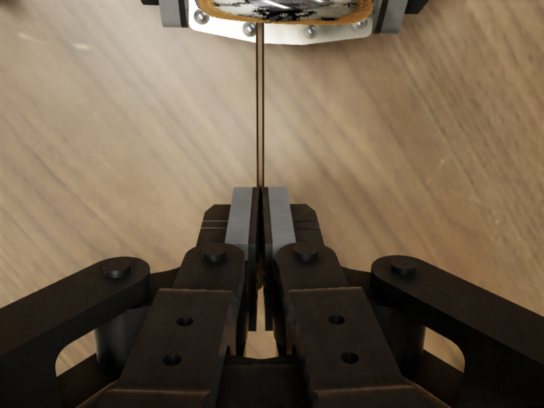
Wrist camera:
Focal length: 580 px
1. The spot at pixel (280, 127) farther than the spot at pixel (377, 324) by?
119 millimetres.
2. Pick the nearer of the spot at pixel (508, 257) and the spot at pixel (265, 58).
The spot at pixel (265, 58).
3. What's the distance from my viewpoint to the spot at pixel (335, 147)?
208 millimetres.
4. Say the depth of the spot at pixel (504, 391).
92 millimetres.
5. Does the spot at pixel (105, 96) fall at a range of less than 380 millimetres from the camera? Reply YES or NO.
YES.
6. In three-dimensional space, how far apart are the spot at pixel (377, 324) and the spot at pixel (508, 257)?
160 millimetres.
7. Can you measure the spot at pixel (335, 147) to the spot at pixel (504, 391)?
127 millimetres.
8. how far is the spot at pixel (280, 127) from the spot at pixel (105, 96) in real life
61 millimetres.
